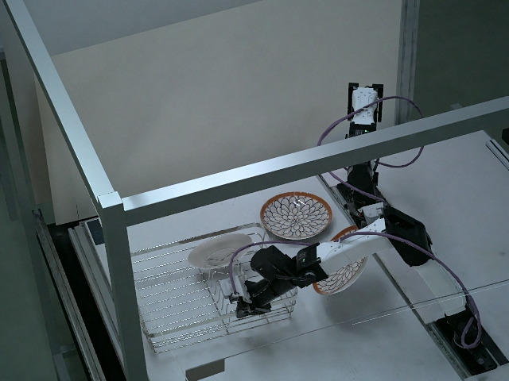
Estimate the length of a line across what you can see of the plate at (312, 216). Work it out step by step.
Actual span ~ 20.4 cm
Opposite edges: (260, 215), (332, 215)
Apparent span = 332 - 260 = 72 px
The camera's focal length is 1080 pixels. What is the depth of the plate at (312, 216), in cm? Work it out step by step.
Depth = focal length * actual span / apparent span = 1080 * 20.4 / 72 = 306.0 cm
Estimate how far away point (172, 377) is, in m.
2.670
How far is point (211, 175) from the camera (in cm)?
157.6
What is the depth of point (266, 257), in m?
2.520
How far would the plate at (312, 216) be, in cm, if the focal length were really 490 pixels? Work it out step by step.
Depth = focal length * actual span / apparent span = 490 * 20.4 / 72 = 138.8 cm
